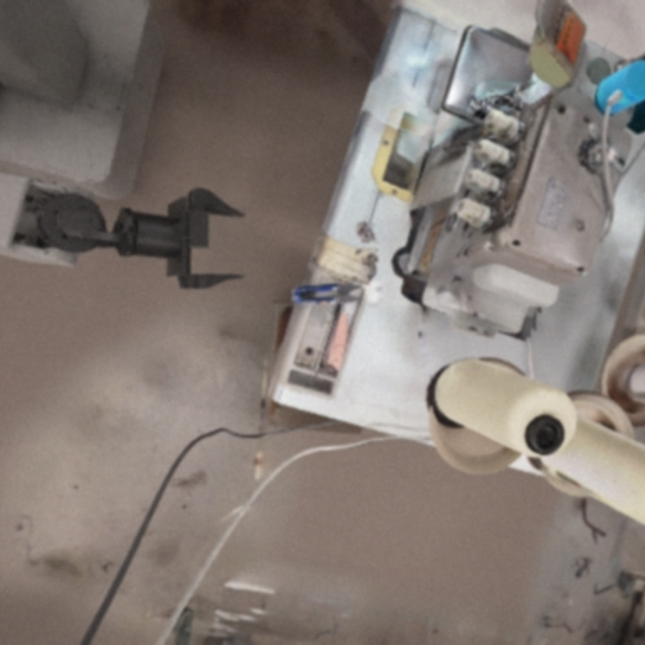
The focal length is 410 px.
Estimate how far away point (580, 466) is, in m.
0.390
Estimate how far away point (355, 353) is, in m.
0.631
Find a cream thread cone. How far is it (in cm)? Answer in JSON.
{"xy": [492, 397], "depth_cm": 33.5}
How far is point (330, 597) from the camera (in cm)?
146.3
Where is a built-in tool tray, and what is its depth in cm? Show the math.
Location: (308, 355)
Endpoints: (300, 392), (340, 273)
Size in pixels = √((340 − 300)² + (392 − 273)²) = 126 px
Physical size ≈ 18.8 cm
Depth = focal length × physical size / size in pixels = 410 × 18.8 / 126 = 61.2 cm
